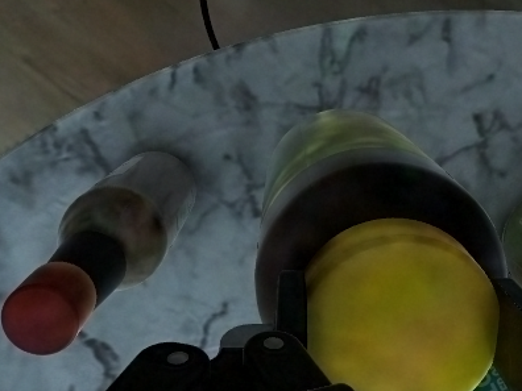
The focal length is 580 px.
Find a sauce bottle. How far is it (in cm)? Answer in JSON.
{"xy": [116, 241], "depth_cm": 23.3}
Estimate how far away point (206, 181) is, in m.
0.359
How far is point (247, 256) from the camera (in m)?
0.370
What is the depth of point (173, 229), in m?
0.280
